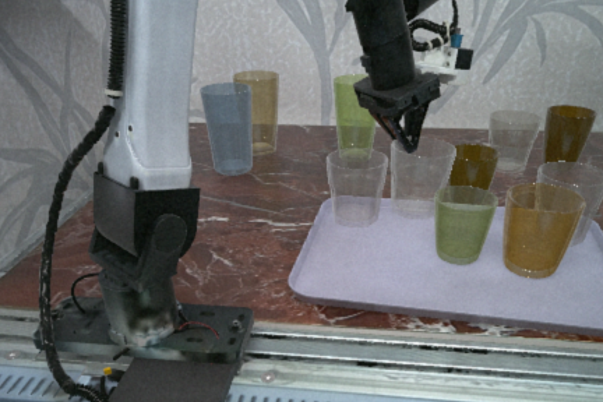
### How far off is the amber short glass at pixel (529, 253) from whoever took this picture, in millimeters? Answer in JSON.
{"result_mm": 587}

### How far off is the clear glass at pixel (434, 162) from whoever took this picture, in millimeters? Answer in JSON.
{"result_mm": 636}

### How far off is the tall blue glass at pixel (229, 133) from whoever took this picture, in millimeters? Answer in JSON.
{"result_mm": 853}

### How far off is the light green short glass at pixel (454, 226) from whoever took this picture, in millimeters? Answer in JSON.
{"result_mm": 604}

